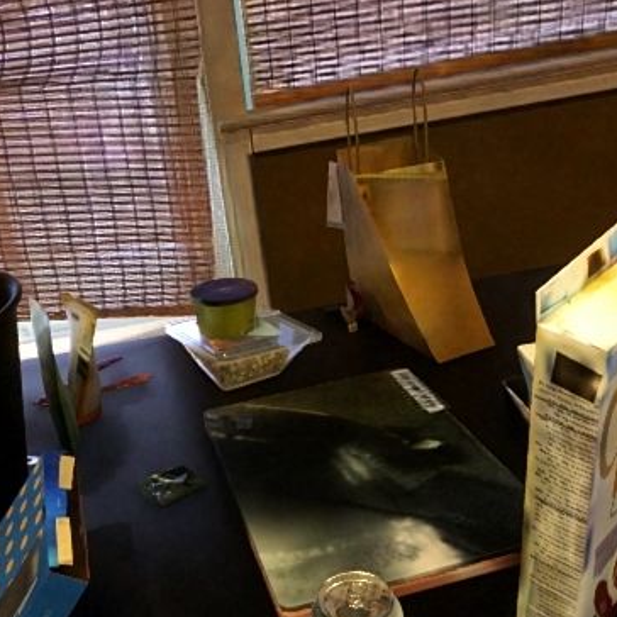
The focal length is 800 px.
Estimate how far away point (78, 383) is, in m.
1.074
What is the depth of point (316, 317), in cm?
133.0
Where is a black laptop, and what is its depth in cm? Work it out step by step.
Pixel: (348, 468)
Edges: (241, 520), (491, 453)
Size in pixels = √((491 − 241)² + (520 − 453)²) = 259 px
Actual size ≈ 28.2 cm
Distance = focal length × actual size ÷ size in pixels = 800 × 28.2 ÷ 259 = 87.1 cm
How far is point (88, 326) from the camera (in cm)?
102.4
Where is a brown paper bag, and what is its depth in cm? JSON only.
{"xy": [404, 173], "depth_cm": 103.3}
